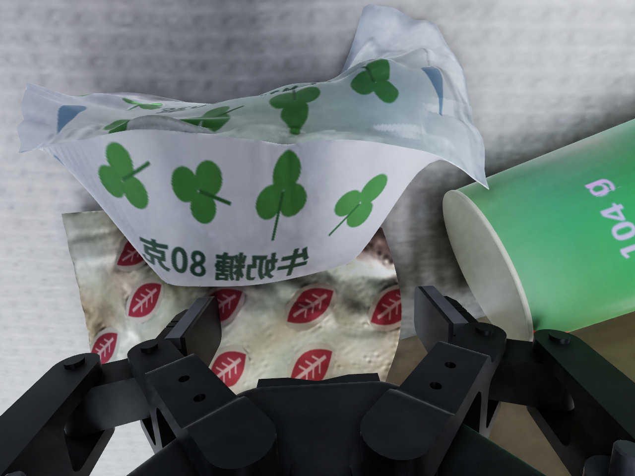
Camera-to-surface at x=85, y=146 range? Answer in m.
roughly 0.084 m
How long would a straight line from the surface at x=295, y=280 to the surface at x=517, y=187 be? Answer in m.
roughly 0.091 m
From this vantage point, how far off is the surface at x=461, y=122? Answer in m.
roughly 0.108 m
Is it the case that the surface at x=289, y=308 is closer to the camera than the surface at x=517, y=187?
no
